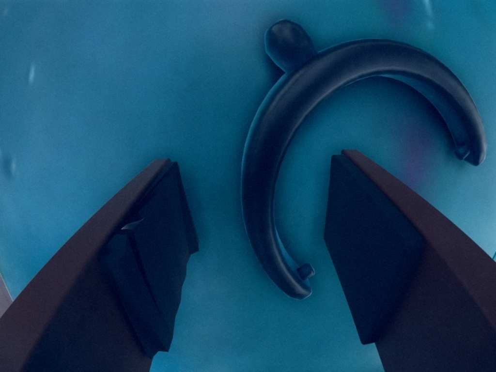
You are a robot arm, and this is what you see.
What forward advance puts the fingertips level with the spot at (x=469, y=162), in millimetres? 9 millimetres.
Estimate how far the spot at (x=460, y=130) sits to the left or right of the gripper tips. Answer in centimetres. 6.9 centimetres to the right.
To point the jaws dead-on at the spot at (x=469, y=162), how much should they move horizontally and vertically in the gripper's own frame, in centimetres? 7.9 centimetres to the right; 1.1 centimetres up.
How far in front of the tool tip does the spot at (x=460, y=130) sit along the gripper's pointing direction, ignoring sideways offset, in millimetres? 9 millimetres.
